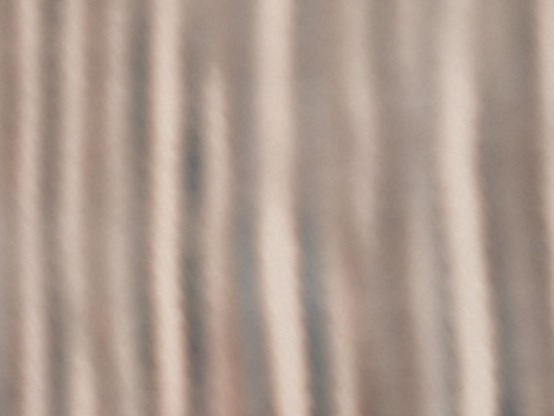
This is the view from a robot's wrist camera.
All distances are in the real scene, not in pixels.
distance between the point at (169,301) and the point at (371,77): 2cm
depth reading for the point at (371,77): 9cm
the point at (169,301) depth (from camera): 9cm
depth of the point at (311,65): 9cm
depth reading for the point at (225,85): 9cm
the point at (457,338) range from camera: 9cm
